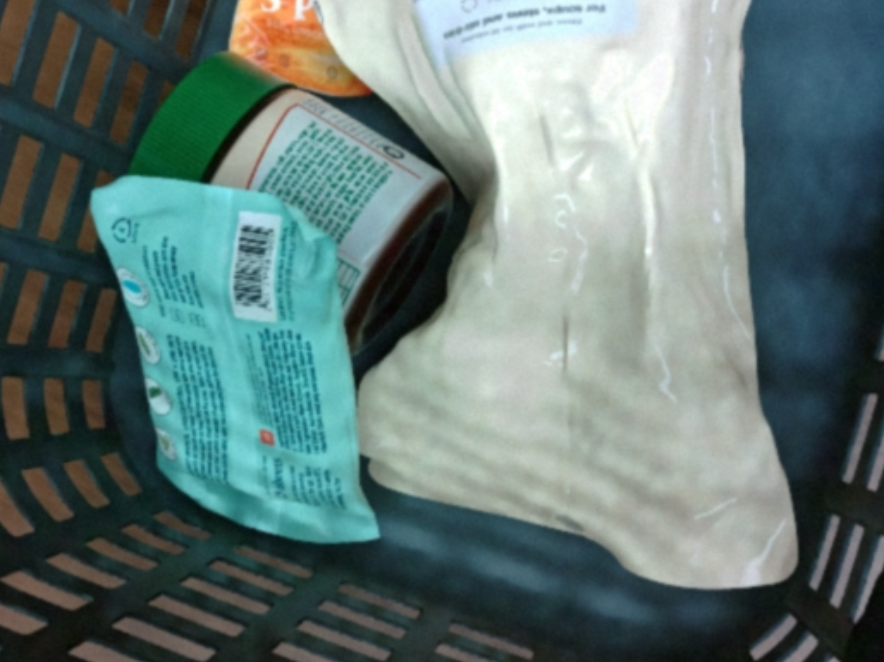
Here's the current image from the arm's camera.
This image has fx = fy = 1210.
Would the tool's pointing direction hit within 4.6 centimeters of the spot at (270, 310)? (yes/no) no
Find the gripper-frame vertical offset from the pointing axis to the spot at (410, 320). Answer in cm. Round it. The up/down move of the end effector in its own frame that lines it up with the spot at (410, 320) is 14 centimeters down.
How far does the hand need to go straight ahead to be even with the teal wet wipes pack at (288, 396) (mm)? Looks like 210 millimeters.
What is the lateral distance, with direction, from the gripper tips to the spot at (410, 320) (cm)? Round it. 2 centimeters to the right, roughly.
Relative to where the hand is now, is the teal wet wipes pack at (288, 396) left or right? Going by the photo, left.
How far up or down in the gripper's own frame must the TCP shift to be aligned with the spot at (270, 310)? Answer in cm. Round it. The TCP, moving up or down in the gripper's own frame to center on the spot at (270, 310), needs to go 10 centimeters down.
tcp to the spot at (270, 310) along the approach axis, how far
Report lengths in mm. Roughly 210 millimeters.
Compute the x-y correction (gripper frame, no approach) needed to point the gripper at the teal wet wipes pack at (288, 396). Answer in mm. You'd move 16 millimeters to the left and 133 millimeters down.
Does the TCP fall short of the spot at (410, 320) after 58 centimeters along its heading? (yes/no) no
